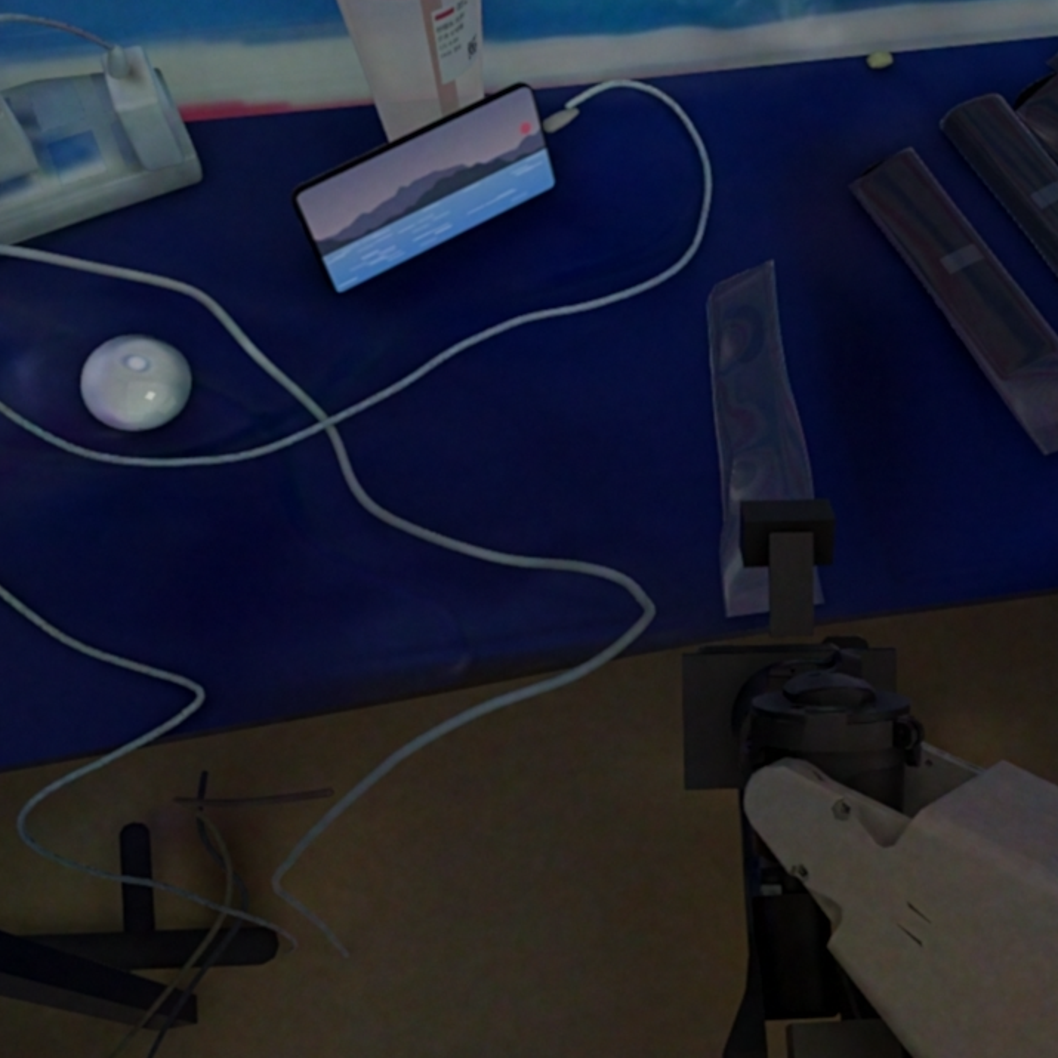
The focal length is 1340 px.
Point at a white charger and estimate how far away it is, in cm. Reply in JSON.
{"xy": [141, 96], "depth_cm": 77.2}
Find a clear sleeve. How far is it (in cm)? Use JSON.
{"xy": [925, 225], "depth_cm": 83.5}
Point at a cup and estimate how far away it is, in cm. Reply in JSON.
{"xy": [410, 22], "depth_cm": 71.7}
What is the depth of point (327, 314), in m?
0.820
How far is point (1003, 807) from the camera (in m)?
0.475
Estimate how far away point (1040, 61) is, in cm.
91.7
